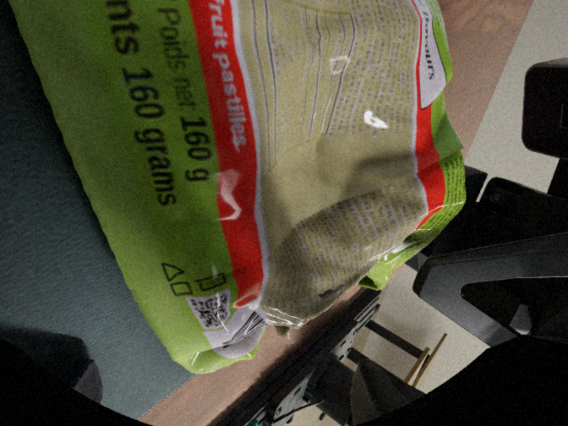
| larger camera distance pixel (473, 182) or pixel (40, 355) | pixel (473, 182) |
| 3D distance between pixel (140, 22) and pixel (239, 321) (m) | 0.072 |
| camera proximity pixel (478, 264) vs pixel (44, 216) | pixel (44, 216) |
